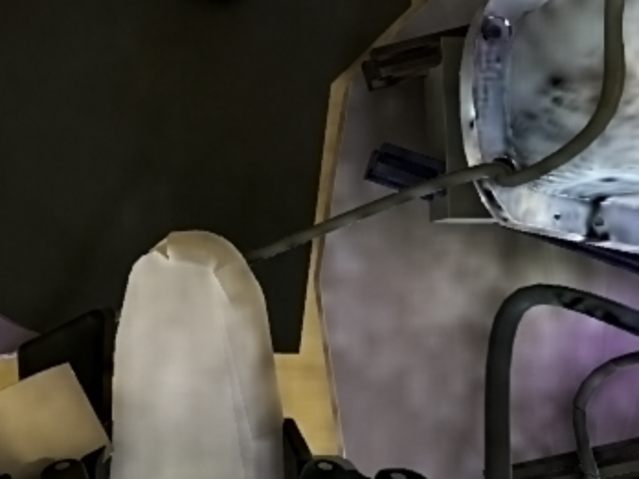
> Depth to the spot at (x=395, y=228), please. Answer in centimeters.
27.2
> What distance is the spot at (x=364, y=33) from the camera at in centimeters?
29.2
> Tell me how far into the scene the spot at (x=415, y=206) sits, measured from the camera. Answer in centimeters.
27.7
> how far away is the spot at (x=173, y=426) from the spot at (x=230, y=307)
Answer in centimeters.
4.6
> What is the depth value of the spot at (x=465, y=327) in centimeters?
27.9
